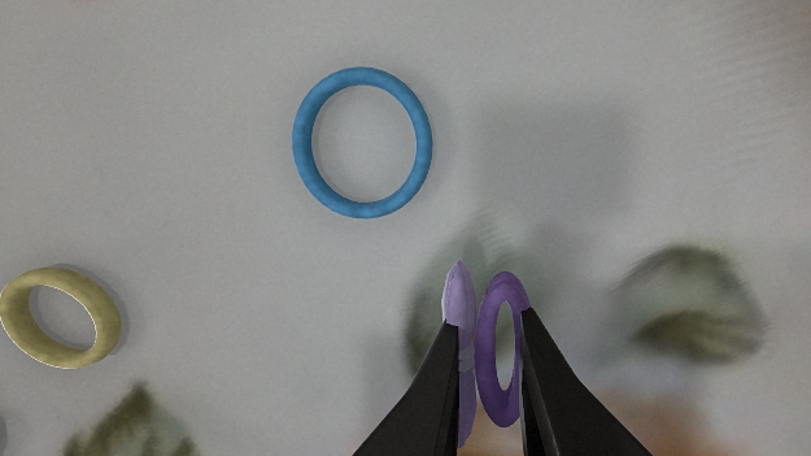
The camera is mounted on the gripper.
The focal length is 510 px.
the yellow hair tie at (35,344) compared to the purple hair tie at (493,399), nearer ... the purple hair tie
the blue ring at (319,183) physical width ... 39 mm
